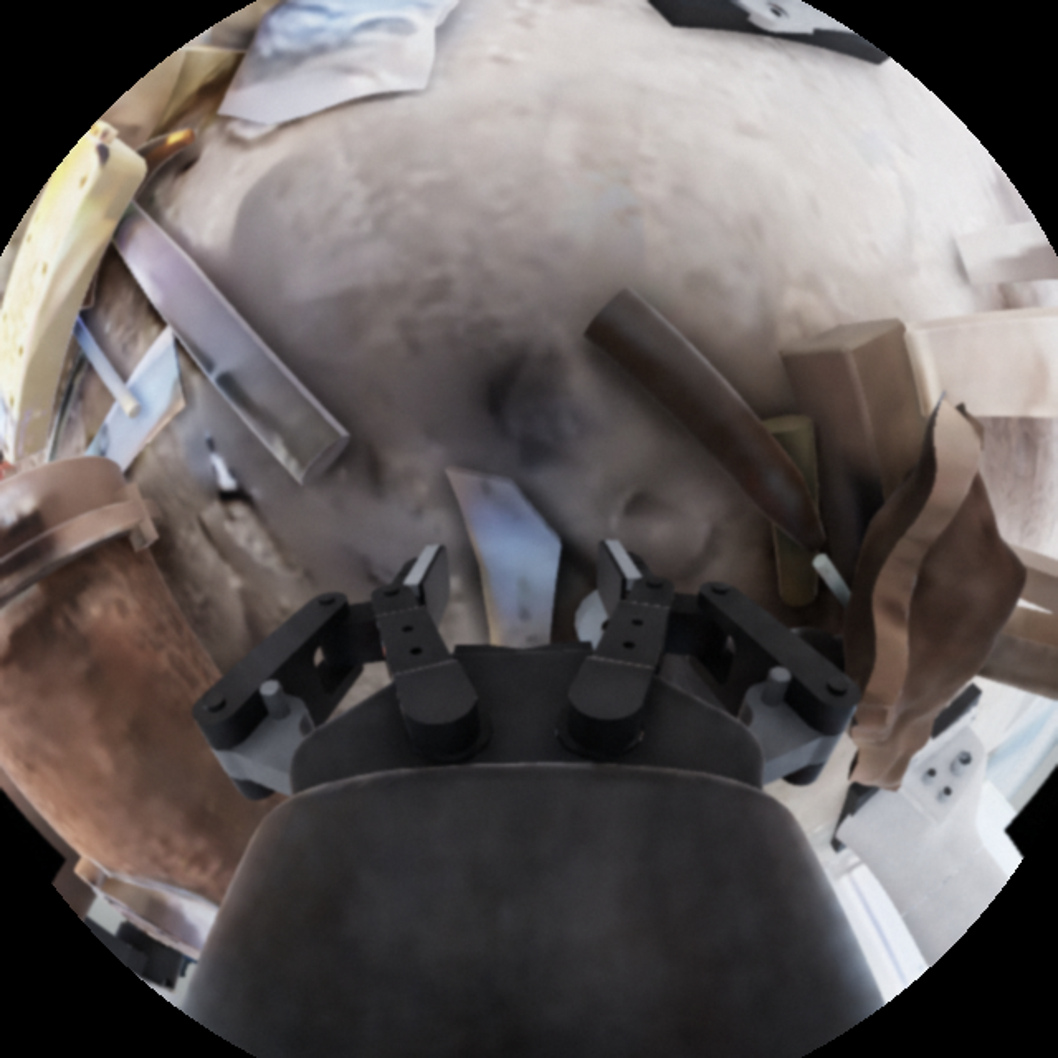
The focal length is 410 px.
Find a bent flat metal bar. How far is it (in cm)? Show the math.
Location: (521, 541)
Endpoints: (477, 560), (560, 539)
Size in pixels = √((560 − 477)² + (560 − 539)²) = 86 px
True size ≈ 3.3 cm
Distance = focal length × true size ÷ size in pixels = 410 × 3.3 ÷ 86 = 15.7 cm
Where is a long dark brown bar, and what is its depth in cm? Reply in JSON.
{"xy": [642, 331], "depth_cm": 11.9}
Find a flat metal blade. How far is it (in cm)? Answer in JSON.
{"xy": [149, 377], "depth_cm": 13.1}
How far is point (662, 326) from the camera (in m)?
0.120
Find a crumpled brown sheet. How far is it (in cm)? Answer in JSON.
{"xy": [916, 619], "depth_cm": 10.8}
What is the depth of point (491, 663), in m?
0.082
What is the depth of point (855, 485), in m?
0.136
